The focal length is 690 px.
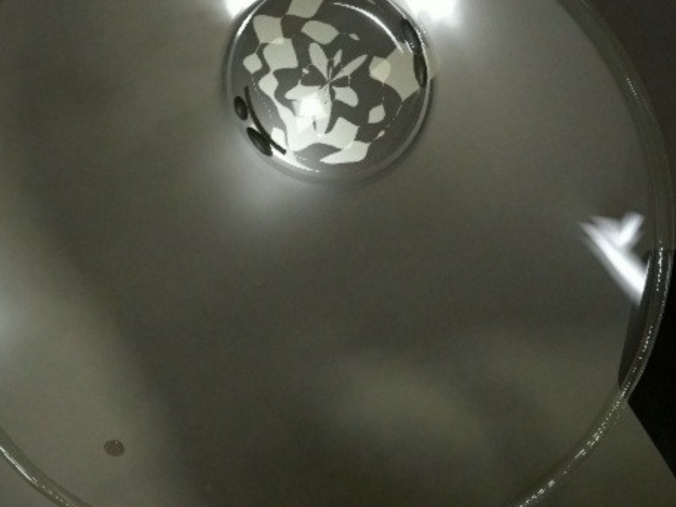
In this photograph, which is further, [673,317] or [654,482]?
[654,482]

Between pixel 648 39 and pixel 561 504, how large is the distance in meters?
0.174

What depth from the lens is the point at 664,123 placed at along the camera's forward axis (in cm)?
21.7

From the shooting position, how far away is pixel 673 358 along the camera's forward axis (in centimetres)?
7.8

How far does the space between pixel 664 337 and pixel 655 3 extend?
160 millimetres

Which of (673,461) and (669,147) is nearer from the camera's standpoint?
(673,461)

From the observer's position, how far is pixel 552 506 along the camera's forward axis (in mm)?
271

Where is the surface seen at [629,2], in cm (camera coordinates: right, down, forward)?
(8.6, -7.4, 20.4)

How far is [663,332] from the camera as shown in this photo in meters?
0.081

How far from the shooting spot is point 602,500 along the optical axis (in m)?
0.269

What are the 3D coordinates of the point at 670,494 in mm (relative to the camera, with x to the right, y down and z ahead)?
(128, 93, 268)

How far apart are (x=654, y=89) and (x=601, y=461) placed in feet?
0.454

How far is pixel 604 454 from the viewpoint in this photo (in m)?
0.262

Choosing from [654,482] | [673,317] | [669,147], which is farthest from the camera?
[654,482]

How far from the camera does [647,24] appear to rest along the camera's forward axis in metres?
0.207

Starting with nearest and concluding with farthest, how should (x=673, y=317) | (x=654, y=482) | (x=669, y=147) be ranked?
1. (x=673, y=317)
2. (x=669, y=147)
3. (x=654, y=482)

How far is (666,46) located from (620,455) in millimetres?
149

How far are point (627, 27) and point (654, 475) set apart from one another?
6.54 inches

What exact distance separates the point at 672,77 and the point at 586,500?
0.526ft

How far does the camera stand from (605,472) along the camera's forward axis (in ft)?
0.868

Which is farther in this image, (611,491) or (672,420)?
(611,491)

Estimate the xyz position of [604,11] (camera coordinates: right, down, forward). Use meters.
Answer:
(0.079, -0.072, 0.205)

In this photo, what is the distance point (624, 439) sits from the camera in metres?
0.259
